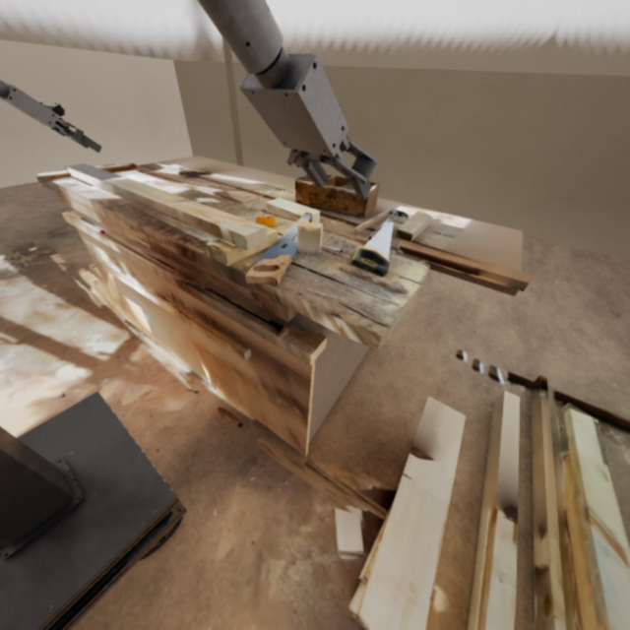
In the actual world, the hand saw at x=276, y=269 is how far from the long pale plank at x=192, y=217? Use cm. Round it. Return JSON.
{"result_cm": 38}
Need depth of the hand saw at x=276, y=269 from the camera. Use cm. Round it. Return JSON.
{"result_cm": 86}
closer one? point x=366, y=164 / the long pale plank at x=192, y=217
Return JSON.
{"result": "point x=366, y=164"}
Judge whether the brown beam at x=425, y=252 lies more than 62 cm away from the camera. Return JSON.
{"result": true}
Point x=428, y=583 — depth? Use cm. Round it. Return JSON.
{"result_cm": 78}
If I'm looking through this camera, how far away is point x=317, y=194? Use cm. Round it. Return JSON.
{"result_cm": 140}
